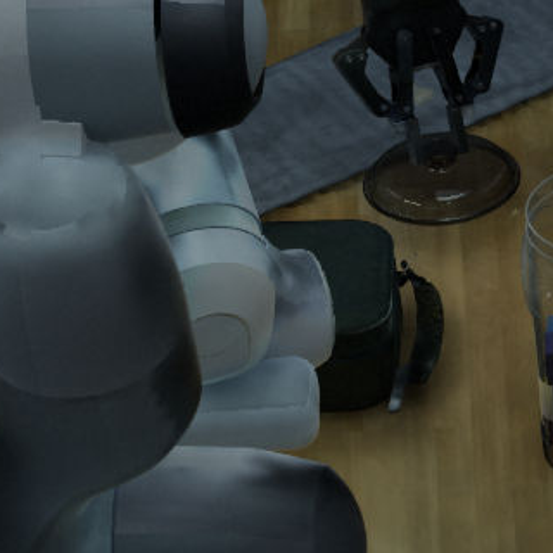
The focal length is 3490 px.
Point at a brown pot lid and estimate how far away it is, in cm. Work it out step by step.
Position in the image: (460, 192)
Edge pixels: (365, 178), (520, 178)
Size in pixels = 520 - 365 = 155 px
Physical size: about 12.4 cm
Depth = focal length * physical size / size in pixels = 3490 * 12.4 / 155 = 279.2 cm
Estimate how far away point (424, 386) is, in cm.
259.6
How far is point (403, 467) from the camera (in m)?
2.518
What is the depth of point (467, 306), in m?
2.675
